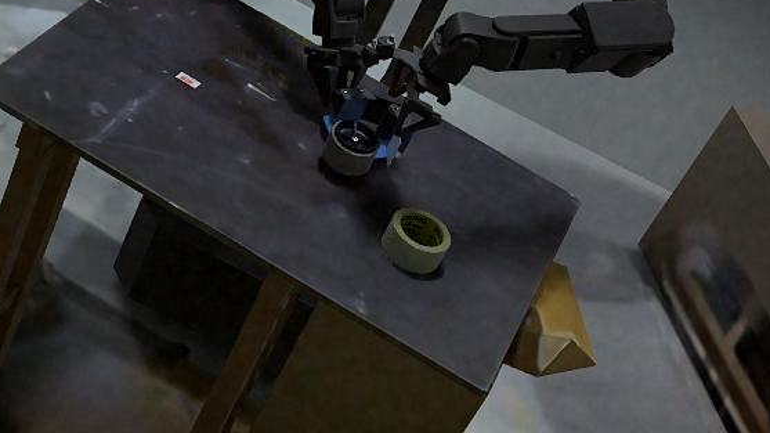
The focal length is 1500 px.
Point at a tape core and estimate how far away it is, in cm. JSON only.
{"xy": [350, 163], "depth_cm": 244.9}
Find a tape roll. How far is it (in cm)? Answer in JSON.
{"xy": [434, 242], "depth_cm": 241.2}
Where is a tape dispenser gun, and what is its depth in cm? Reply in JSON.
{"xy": [358, 108], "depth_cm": 254.3}
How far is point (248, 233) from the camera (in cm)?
228.8
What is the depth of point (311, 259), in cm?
229.7
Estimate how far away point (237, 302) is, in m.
3.054
